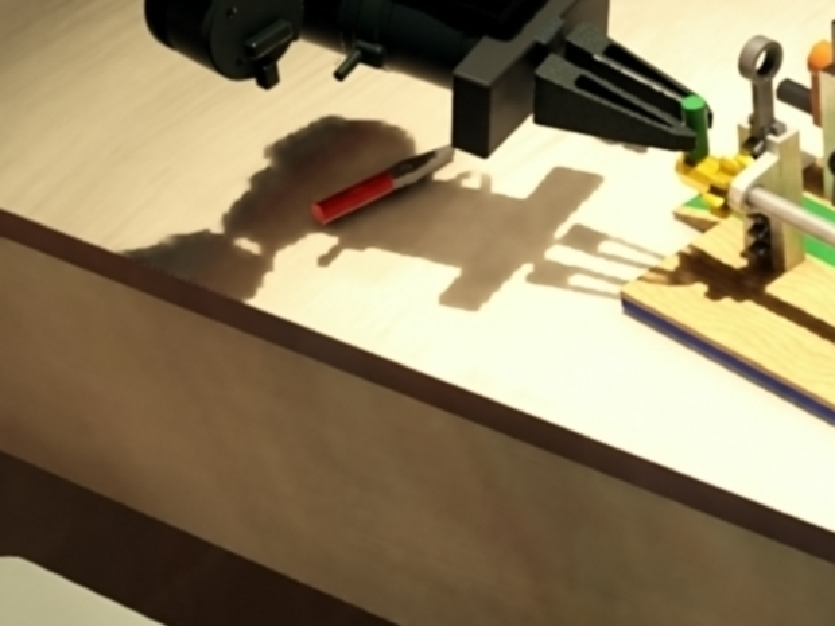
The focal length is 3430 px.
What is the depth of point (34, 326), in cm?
172.4
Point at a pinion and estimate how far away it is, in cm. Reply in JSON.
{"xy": [703, 172], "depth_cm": 152.7}
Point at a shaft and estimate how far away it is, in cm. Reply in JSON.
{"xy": [777, 212], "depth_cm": 150.5}
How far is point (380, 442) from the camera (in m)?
1.597
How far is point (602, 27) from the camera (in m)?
1.596
